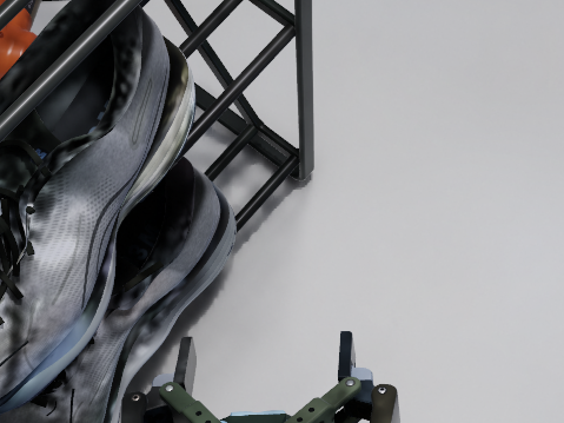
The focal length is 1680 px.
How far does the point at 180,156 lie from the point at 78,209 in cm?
11.2

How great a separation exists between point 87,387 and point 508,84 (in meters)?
0.435

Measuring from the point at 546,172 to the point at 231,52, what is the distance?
0.274 meters

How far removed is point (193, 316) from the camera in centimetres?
128.2

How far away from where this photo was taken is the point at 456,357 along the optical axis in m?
1.262

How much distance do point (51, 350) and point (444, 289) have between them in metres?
0.391

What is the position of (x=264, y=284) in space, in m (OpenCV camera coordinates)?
(-0.013, 0.056, 1.291)

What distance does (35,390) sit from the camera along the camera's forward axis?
3.265 ft

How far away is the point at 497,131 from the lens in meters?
1.336

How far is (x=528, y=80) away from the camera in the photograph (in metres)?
1.353

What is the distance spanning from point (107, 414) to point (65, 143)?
0.288 metres

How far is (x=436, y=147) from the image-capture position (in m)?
1.332

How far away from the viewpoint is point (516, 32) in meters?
1.371

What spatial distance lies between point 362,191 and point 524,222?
12.9 cm

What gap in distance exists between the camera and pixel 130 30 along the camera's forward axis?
983 mm

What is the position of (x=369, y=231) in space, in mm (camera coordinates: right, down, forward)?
(68, 16, 1305)

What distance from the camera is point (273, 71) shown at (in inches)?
53.68

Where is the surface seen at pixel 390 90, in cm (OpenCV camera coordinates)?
(8.7, -9.8, 135.4)
